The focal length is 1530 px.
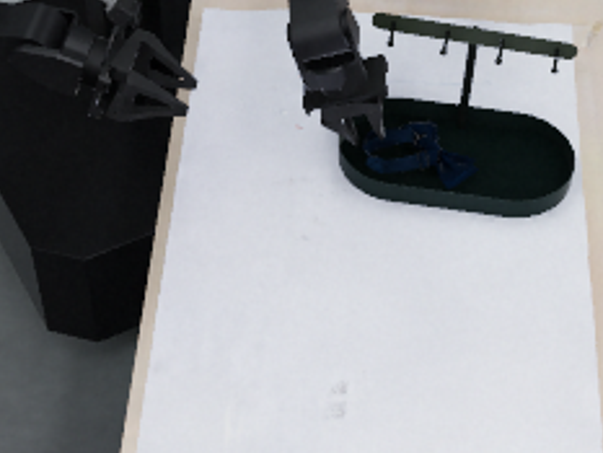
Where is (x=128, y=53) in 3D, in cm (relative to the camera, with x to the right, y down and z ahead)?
(-18.9, -19.0, 168.6)

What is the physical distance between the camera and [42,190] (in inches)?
95.83

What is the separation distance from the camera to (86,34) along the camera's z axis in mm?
1678

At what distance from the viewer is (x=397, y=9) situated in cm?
215.0

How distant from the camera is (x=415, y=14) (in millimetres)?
2143

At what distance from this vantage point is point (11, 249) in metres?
2.546

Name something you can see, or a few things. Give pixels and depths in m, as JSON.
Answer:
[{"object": "black peg stand", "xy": [529, 174], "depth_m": 1.905}, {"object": "dark navy bow tie", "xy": [454, 177], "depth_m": 1.887}]

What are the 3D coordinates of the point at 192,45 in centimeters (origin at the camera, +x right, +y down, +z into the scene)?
(-14.8, -24.7, 210.1)

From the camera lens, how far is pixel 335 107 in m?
1.804

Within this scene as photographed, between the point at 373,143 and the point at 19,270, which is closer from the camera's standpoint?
the point at 373,143

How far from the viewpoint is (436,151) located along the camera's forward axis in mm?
1905

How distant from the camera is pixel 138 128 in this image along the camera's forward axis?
252.4 cm

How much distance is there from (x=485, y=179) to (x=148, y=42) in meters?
0.466

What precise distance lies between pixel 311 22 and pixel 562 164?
396mm

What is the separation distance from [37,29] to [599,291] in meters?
0.717

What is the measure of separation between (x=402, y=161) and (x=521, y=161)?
15.3 cm

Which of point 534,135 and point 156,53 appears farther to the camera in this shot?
point 534,135

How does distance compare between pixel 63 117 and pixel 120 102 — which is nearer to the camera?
pixel 120 102
